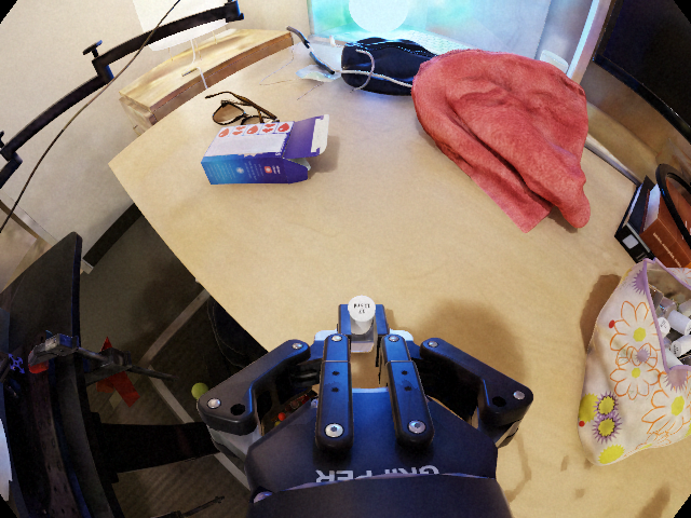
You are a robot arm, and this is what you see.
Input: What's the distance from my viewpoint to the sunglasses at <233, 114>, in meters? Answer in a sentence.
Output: In this image, the depth of the sunglasses at <233, 114> is roughly 0.400 m.
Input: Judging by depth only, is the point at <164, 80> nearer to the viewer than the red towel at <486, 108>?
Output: no
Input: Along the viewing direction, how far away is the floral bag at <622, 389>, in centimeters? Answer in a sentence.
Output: The floral bag at <622, 389> appears at a camera distance of 14.1 cm.
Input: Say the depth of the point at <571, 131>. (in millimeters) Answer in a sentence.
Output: In camera coordinates, the point at <571, 131> has a depth of 255 mm.
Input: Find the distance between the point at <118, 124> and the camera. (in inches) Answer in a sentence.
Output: The point at <118, 124> sits 36.1 in from the camera.
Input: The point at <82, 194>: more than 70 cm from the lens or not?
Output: yes
